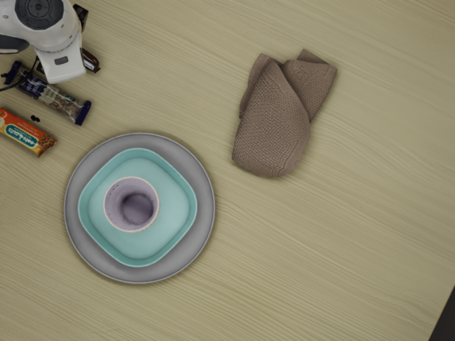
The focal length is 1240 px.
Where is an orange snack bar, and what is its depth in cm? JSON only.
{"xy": [24, 135], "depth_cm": 216.2}
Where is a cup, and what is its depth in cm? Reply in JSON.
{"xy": [121, 200], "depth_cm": 213.2}
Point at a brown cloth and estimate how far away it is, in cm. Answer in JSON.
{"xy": [302, 92], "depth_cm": 216.3}
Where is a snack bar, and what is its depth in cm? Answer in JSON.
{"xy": [61, 106], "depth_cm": 217.5}
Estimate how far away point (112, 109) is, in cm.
218.9
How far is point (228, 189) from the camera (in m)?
2.170
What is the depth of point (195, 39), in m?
2.199
